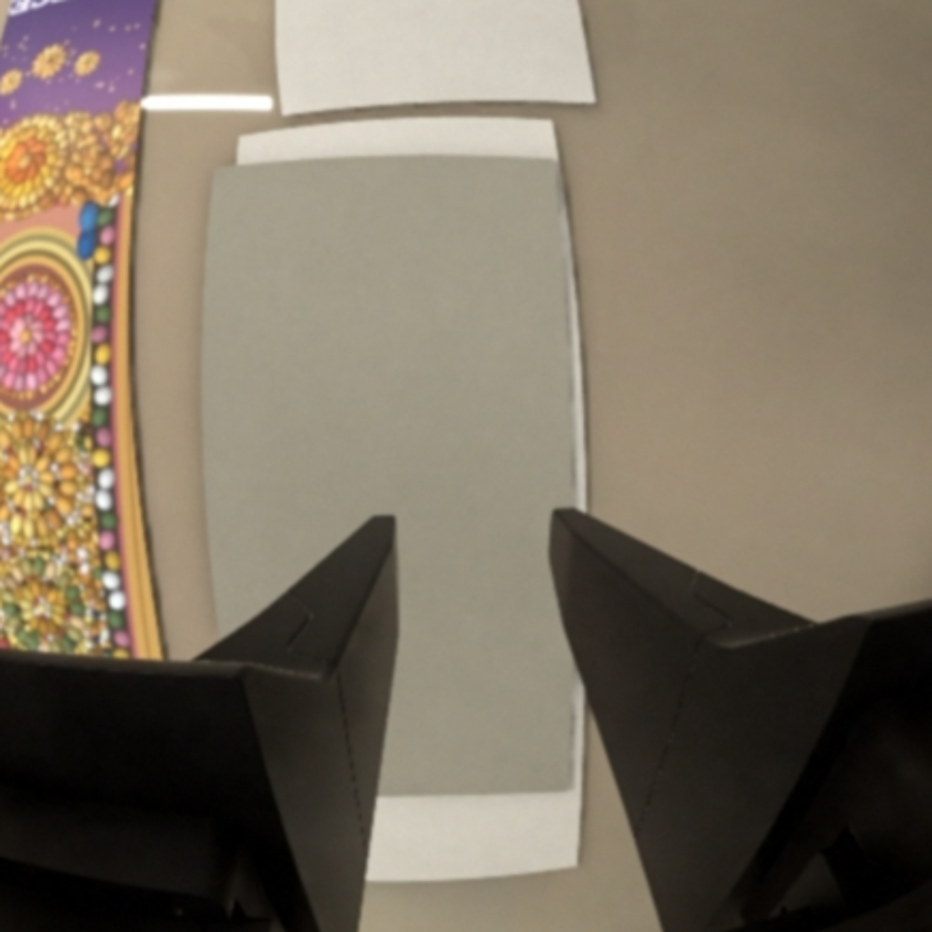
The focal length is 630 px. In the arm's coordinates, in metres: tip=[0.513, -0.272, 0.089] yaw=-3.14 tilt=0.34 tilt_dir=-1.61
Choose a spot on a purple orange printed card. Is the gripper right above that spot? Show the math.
Purple orange printed card: at (24, 486)
Where the gripper would land: (436, 482)
Error right in the image ≈ -0.173 m
Error up in the image ≈ 0.003 m
Image right, in the arm's axes = (cos(yaw), sin(yaw)) = (cos(-3.14), sin(-3.14)) = (-1.000, -0.002)
Image up, in the arm's axes = (-sin(yaw), cos(yaw)) = (0.002, -1.000)
Move = error right · image right + error up · image up = -0.173 · (-1.000, -0.002) + 0.003 · (0.002, -1.000) = (0.173, -0.003) m
Goal = tip + move = (0.513, -0.272) + (0.173, -0.003) = (0.686, -0.275) m
Distance to move = √(0.173² + (-0.003)²) = 0.173 m
Lined up (within 0.02 m)? 0.173 ≥ 0.02, so no
